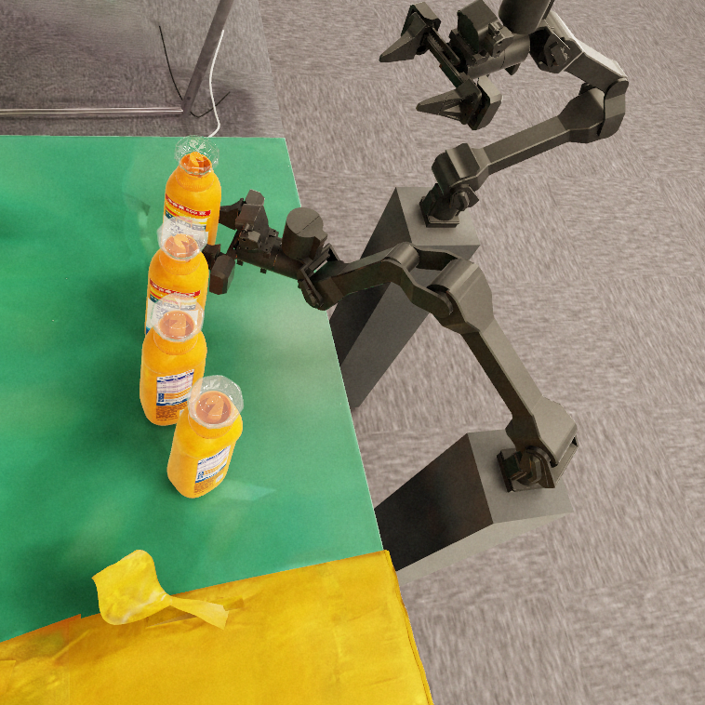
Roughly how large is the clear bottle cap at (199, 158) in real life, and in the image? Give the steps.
Actual span ≈ 6.4 cm
Edge pixels: (180, 139), (211, 170)
Span in pixels = √((211 - 180)² + (170 - 139)²) = 44 px
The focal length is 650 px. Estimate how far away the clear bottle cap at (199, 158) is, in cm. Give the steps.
Distance from the camera = focal length × actual span / span in pixels = 650 × 6.4 / 44 = 94.5 cm
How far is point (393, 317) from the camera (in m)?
1.458
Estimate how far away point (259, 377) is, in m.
1.113
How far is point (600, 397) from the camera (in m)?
2.162
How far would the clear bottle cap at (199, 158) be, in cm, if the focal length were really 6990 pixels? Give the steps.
Distance from the camera = focal length × actual span / span in pixels = 6990 × 6.4 / 44 = 1016.7 cm
